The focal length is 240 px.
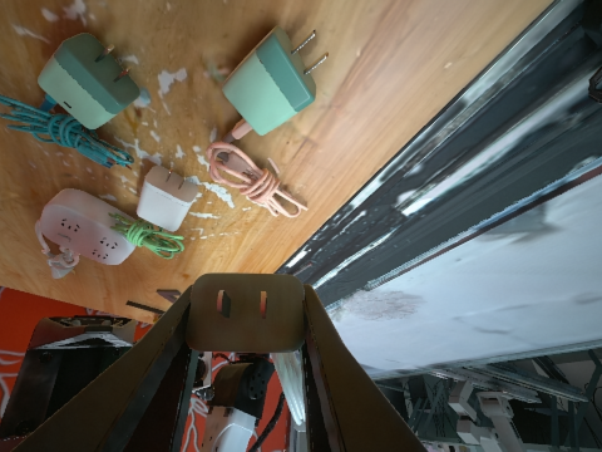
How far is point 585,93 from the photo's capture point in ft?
0.56

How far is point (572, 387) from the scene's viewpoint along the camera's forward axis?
0.76 m

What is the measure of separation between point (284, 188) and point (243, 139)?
0.06 meters

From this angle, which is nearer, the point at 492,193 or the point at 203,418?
the point at 492,193

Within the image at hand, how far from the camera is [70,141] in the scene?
16.9 cm

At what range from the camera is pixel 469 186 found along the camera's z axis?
22.7cm

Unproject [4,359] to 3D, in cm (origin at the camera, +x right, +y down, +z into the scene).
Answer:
(-65.3, 29.3, 44.9)

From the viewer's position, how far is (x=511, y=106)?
0.18 metres

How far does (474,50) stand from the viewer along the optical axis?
0.15 meters

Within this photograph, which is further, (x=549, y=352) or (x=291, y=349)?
(x=549, y=352)

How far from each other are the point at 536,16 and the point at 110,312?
79.0 cm

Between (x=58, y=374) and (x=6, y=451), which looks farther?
(x=58, y=374)

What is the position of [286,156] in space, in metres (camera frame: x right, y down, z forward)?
(-0.015, -0.060, 0.205)

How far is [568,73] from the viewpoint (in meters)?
0.16

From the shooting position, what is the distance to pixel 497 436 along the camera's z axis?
64.3cm

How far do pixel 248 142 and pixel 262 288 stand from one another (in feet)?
0.48

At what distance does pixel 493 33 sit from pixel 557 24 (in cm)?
3.1

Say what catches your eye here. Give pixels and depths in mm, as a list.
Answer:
- white plug [174, 201]: 211 mm
- white power socket [64, 212]: 223 mm
